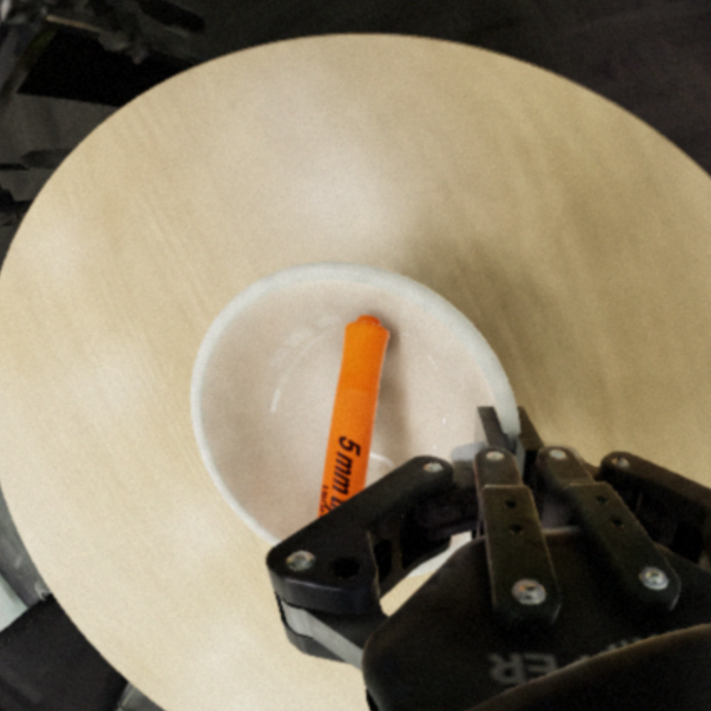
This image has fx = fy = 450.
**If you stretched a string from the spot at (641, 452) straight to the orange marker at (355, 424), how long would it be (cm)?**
17.6 cm.

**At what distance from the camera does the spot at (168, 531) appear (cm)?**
35.4 cm.

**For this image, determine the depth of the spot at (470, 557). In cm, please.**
8.3 cm.

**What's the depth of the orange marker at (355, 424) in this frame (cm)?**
17.3 cm.

